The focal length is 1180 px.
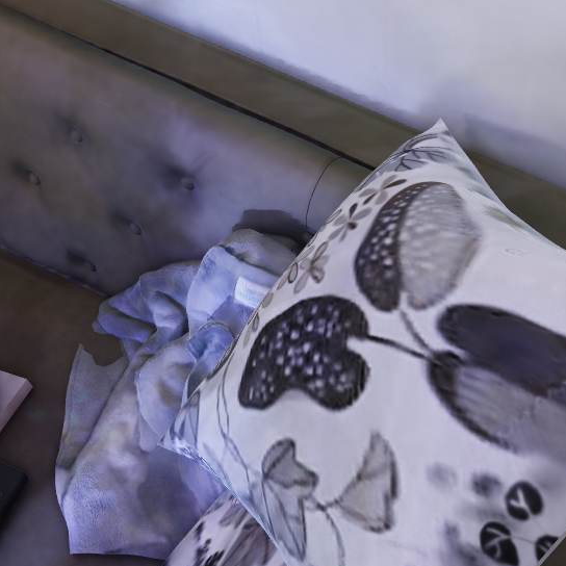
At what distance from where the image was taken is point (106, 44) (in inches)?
57.12

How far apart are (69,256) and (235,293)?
0.39 meters

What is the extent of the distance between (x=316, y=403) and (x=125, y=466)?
43.8 cm

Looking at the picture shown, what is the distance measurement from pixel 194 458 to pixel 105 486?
0.706ft

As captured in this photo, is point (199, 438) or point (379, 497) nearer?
point (379, 497)

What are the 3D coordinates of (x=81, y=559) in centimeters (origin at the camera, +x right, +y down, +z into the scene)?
(-23.5, 32.3, 138.4)

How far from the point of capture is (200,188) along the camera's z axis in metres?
1.39

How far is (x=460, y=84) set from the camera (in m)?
1.26

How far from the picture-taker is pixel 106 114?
1393 millimetres

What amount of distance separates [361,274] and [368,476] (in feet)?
0.60

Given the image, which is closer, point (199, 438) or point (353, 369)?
point (353, 369)

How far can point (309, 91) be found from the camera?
4.607ft

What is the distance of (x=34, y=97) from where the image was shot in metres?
1.44

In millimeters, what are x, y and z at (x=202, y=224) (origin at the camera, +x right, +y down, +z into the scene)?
(-97, -71, 1425)

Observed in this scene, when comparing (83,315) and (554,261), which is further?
(83,315)

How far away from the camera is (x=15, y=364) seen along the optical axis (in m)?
1.54

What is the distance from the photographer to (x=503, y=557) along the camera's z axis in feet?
3.12
